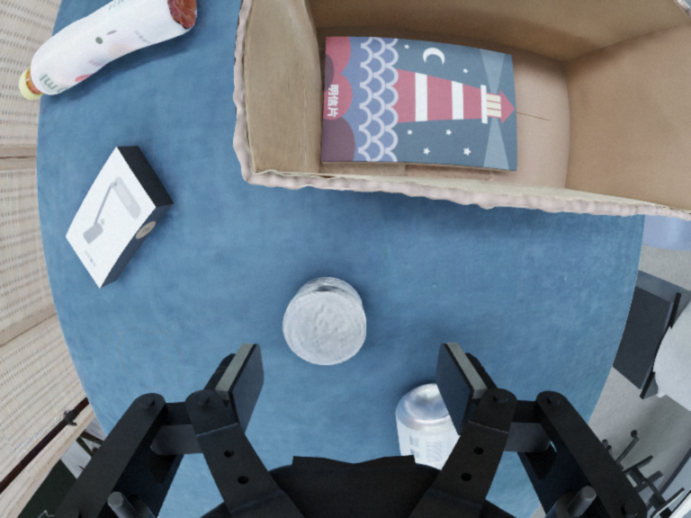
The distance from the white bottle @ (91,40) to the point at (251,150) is 0.248 m.
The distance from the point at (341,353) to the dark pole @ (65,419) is 0.819 m.
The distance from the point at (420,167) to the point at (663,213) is 0.170 m.
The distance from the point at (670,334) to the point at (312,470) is 0.497 m.
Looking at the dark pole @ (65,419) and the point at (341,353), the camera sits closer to the point at (341,353).
